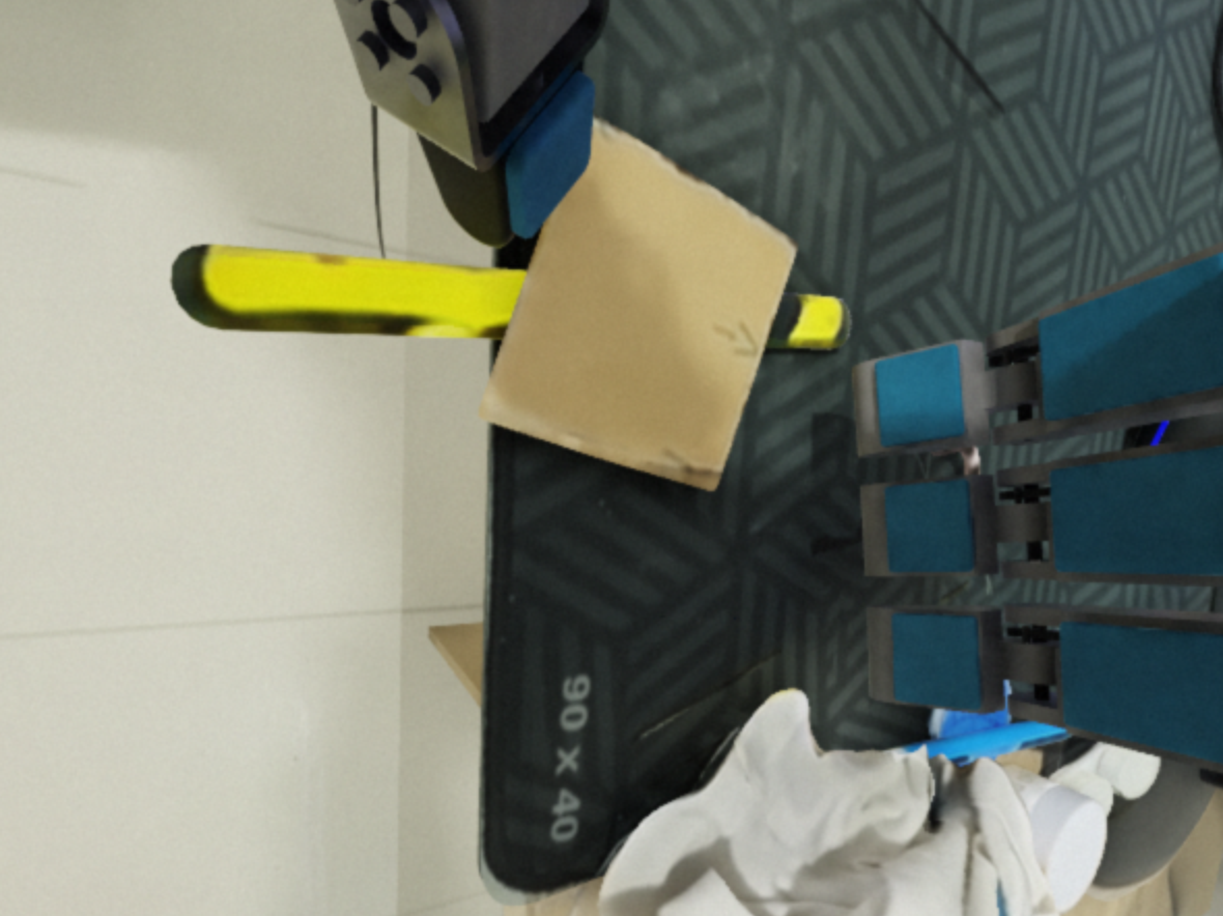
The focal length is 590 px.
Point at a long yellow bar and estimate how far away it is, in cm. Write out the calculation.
Pixel: (401, 289)
Edges: (343, 333), (350, 255)
Size in pixels = sqrt((350 - 343)^2 + (333 - 255)^2) = 78 px
Actual size ≈ 1.6 cm
Depth = focal length * actual size / size in pixels = 590 * 1.6 / 78 = 12.1 cm
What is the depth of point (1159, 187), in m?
0.27
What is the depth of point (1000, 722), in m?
0.26
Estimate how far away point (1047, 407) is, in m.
0.13
